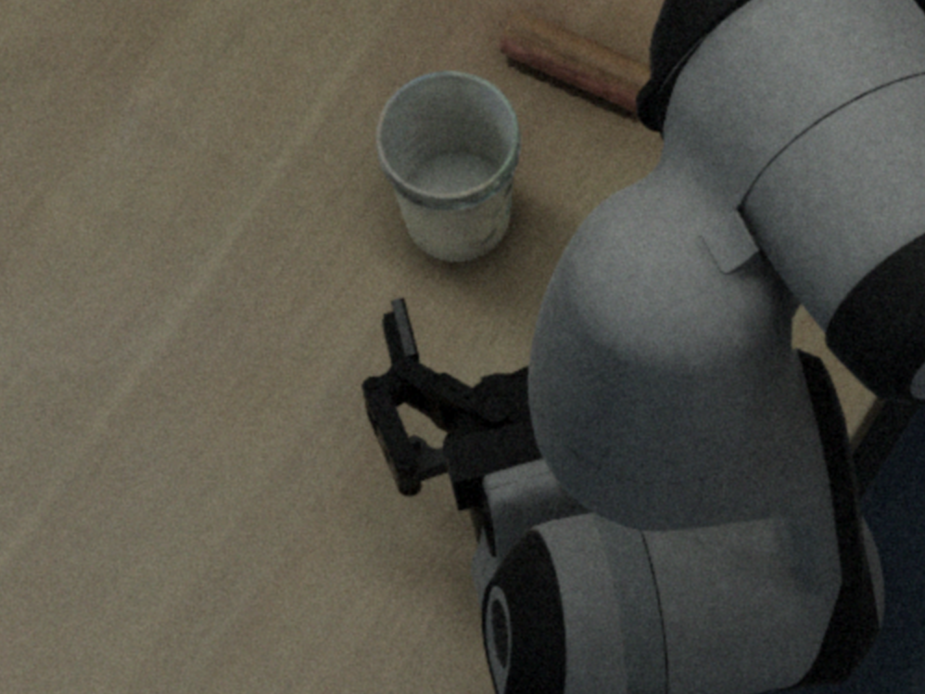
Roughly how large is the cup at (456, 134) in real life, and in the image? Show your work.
Actual span ≈ 7.3 cm
Opposite edges: (376, 134), (519, 134)
Span in the image = 519 - 376 = 143 px
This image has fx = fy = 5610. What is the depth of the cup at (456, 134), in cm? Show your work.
Distance = focal length · actual span / span in the image = 5610 · 7.3 / 143 = 286.4 cm
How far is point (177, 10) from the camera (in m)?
3.026
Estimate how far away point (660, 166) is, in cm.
232.7
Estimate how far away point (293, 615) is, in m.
2.864
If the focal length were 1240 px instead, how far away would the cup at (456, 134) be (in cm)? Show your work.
Distance = focal length · actual span / span in the image = 1240 · 7.3 / 143 = 63.3 cm
